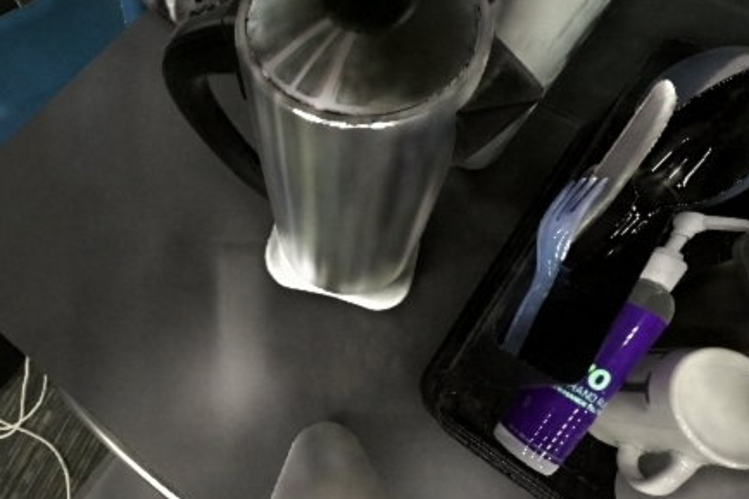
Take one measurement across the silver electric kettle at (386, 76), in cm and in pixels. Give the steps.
Actual span: about 22.2 cm
Edge pixels: (242, 181), (489, 3)
Apparent span = sqrt((489 - 242)^2 + (181 - 3)^2) = 304 px
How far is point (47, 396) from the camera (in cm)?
118.5
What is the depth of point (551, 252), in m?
0.209
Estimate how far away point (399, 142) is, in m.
0.142
